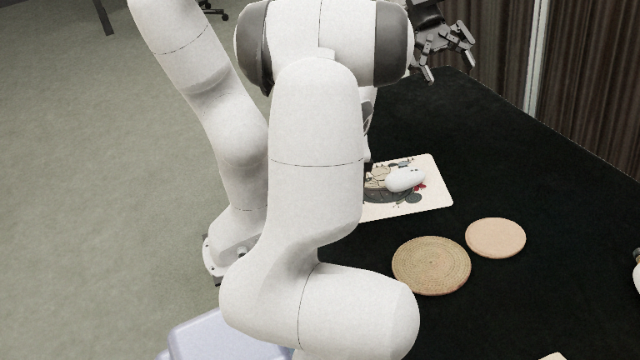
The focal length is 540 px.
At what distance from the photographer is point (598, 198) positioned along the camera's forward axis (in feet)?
3.939

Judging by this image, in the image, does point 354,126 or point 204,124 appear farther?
point 204,124

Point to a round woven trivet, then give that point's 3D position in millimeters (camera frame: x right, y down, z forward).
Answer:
(437, 277), at (235, 197, 1087)

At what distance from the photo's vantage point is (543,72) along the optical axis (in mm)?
1945

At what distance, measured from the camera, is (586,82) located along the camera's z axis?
1811 mm

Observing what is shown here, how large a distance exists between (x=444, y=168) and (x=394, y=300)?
2.639 feet

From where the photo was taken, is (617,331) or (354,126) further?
(617,331)

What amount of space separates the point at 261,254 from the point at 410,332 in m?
0.192

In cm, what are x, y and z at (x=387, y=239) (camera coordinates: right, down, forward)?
(15.1, 13.2, 120.3)

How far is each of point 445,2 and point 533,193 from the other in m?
0.910

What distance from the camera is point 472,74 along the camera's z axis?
6.675 feet

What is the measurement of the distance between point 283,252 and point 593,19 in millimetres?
1513

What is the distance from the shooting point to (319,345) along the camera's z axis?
625 mm

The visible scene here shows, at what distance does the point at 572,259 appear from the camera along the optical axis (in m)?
1.083

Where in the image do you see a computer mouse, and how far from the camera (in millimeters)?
(402, 179), 1305 millimeters

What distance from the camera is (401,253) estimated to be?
1151 millimetres

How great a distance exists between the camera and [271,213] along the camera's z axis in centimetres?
61.8

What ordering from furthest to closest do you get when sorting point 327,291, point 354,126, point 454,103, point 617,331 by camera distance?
point 454,103, point 617,331, point 327,291, point 354,126

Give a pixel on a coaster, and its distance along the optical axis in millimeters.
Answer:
(488, 233), 1162 millimeters

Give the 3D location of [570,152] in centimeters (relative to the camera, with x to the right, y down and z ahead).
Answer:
(61.8, -6.9, 133.6)
